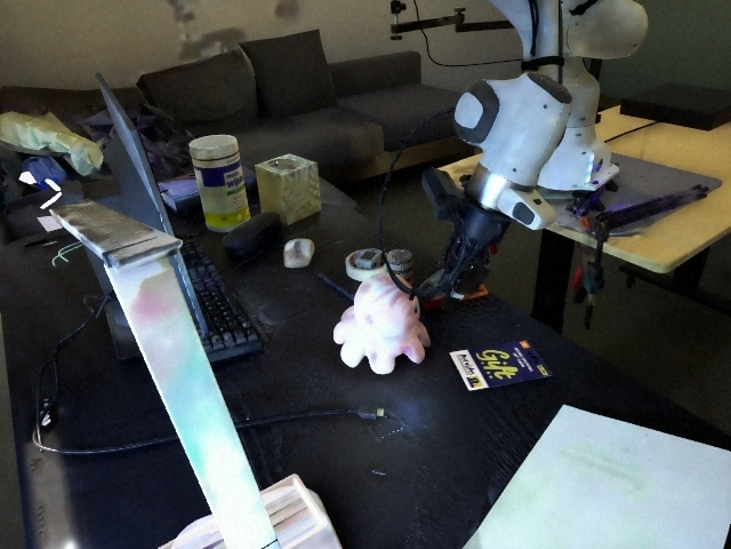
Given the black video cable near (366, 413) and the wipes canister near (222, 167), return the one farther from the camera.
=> the wipes canister
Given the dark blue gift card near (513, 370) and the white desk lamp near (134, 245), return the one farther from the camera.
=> the dark blue gift card
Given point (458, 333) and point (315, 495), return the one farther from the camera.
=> point (458, 333)
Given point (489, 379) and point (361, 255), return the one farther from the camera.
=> point (361, 255)
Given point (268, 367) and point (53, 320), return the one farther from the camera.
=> point (53, 320)
